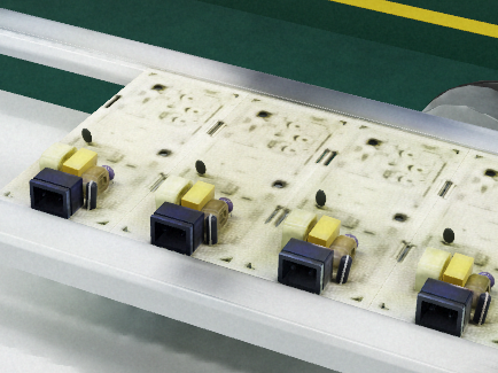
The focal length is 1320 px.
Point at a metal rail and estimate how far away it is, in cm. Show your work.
Pixel: (278, 312)
Edge pixels: (133, 306), (152, 245)
Apparent size = √((152 - 133)² + (306 - 245)²) = 64 px
Real size ≈ 2.8 cm
Depth = focal length · real size / apparent size = 1320 · 2.8 / 64 = 57.7 cm
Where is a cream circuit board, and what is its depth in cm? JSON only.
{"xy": [247, 154], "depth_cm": 68.1}
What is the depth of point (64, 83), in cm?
225.2
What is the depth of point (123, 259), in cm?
59.5
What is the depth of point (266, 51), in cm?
239.7
